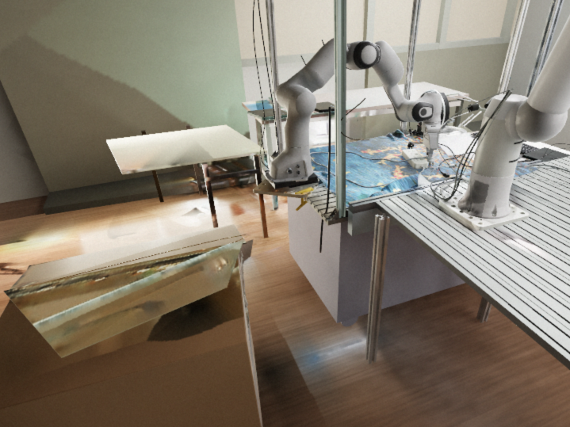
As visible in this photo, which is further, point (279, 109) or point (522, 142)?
point (279, 109)

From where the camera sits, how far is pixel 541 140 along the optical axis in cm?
107.8

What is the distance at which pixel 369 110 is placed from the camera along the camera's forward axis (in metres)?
3.000

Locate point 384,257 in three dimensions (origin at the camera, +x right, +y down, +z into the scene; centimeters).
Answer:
(39.6, 17.5, 145.6)

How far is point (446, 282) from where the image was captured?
1.973m

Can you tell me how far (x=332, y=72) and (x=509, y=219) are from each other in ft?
2.916

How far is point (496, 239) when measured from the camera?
1175 millimetres

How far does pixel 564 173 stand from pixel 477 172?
64.0 cm

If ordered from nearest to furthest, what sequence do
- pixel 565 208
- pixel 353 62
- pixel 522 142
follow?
pixel 522 142 < pixel 565 208 < pixel 353 62

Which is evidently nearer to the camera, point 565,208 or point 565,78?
point 565,78

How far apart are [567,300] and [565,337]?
0.143 m

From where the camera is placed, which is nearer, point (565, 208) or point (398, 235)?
point (565, 208)

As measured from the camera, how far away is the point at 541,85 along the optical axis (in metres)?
1.011

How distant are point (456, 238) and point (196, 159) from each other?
67.13 inches

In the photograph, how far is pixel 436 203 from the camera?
1.408 m

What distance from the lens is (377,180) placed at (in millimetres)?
1787

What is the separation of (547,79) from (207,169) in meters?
1.869

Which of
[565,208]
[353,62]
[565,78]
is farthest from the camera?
[353,62]

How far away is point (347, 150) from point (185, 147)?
114.0 cm

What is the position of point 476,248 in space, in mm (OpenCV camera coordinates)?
(603, 109, 1142)

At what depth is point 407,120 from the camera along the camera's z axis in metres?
1.829

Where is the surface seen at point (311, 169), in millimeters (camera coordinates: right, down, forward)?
(134, -198, 1758)

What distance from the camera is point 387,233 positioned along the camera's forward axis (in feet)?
4.606
